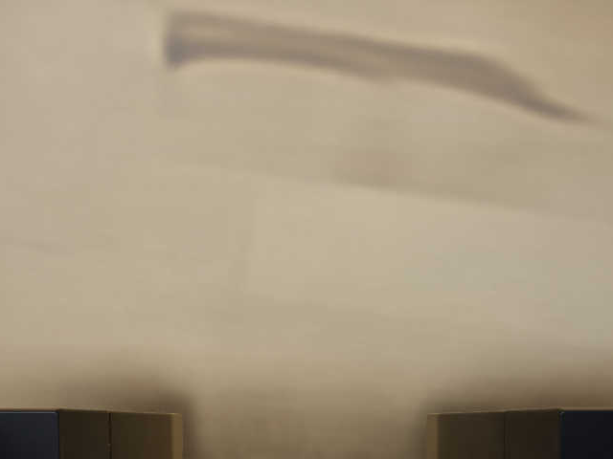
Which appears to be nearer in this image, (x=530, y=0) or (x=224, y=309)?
(x=530, y=0)

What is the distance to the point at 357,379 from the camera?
18.5cm

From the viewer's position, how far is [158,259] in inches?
6.68

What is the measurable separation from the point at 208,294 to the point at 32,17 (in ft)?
0.25

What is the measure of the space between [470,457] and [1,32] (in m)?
0.13

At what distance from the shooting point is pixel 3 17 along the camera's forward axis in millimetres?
146

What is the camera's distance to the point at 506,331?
179 mm

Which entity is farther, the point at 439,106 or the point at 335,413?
the point at 335,413

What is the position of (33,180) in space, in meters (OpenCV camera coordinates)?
(-0.064, -0.012, 0.161)

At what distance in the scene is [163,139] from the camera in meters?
0.16

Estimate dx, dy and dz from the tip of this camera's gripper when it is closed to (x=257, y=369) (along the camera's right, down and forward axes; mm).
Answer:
(-13, -14, 5)

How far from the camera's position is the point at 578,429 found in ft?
0.35

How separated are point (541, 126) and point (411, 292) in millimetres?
50

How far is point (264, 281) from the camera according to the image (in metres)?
0.17

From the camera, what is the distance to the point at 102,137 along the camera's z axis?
0.16m

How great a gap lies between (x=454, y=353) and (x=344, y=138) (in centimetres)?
6.6

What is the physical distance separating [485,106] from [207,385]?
0.10 meters

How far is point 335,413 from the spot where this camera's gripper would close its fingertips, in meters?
0.01

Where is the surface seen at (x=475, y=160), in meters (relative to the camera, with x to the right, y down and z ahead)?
(0.039, -0.016, 0.160)

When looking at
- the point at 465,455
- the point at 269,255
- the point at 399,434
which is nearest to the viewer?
the point at 465,455

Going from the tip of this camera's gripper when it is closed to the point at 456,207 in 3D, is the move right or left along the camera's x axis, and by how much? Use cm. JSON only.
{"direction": "right", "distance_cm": 3.6}

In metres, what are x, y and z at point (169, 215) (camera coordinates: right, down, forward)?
(-0.033, -0.003, 0.165)

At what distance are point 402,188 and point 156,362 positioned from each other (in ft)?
0.26

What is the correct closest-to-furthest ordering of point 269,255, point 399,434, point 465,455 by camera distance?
point 465,455, point 269,255, point 399,434

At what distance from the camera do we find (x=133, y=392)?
186 millimetres

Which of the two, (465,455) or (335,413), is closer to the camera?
(465,455)
